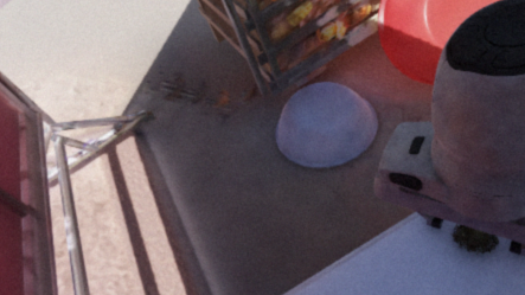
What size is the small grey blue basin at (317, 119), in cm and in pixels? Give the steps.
True span: about 29.9 cm
Edges: (286, 102), (362, 152)
Span in pixels = sqrt((362 - 286)^2 + (152 - 102)^2) = 91 px
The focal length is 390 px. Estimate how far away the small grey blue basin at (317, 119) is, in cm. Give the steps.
Distance = focal length * true span / span in pixels = 390 * 29.9 / 91 = 128.1 cm
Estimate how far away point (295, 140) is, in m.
1.28
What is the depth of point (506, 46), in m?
0.23
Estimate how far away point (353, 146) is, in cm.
123.0
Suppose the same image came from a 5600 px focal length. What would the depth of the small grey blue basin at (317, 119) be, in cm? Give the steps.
Distance = focal length * true span / span in pixels = 5600 * 29.9 / 91 = 1840.0 cm
